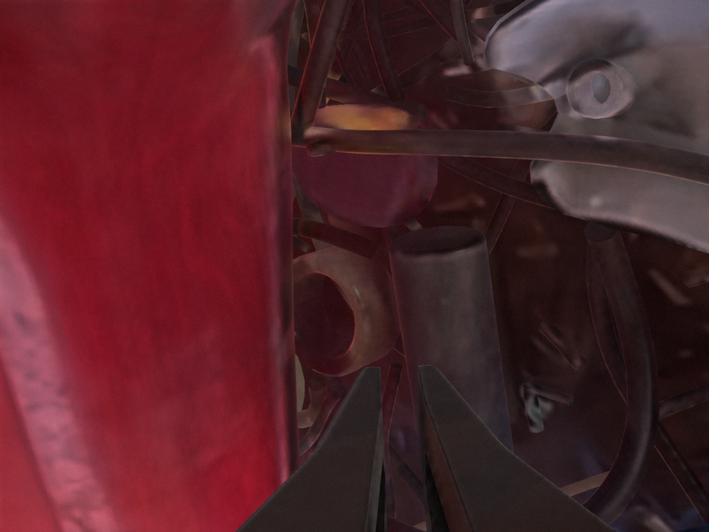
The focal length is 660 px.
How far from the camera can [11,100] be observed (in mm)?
63

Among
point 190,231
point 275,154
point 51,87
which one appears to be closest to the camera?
point 51,87

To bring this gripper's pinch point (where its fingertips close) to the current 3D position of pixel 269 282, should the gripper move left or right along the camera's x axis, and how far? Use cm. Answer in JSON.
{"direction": "left", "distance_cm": 2.2}

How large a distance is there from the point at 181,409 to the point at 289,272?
3.5 cm

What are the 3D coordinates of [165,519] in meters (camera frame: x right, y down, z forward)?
(-0.030, 0.040, 0.105)

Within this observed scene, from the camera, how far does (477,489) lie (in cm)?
6.9

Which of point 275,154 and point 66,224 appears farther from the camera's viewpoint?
point 275,154

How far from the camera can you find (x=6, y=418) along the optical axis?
8.9 centimetres

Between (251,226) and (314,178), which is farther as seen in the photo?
(314,178)

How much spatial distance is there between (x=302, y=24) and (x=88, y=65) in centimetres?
11.7

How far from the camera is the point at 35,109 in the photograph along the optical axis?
2.55 inches

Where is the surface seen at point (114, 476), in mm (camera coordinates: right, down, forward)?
(-35, 31, 96)

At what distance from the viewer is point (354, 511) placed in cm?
6.6

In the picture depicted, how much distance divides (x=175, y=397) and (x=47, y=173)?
3.8cm

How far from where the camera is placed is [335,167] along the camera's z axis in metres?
0.156

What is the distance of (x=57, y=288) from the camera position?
8.0 centimetres

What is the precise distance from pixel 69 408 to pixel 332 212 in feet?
0.294

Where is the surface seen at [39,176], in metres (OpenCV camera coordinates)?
(-0.034, -0.010, 0.070)

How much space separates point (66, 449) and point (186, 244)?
0.113 ft

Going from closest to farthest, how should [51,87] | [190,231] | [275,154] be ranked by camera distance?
[51,87], [190,231], [275,154]

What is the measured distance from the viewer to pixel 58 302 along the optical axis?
81mm

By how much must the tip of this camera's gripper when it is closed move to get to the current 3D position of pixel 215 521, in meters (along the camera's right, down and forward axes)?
(-0.032, 0.022, -0.002)

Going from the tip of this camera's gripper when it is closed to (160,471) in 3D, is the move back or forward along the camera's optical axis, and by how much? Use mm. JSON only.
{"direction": "back", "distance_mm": 17}

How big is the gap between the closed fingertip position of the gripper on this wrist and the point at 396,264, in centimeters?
4.2

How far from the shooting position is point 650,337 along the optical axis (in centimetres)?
13.2

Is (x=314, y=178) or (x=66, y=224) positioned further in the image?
(x=314, y=178)
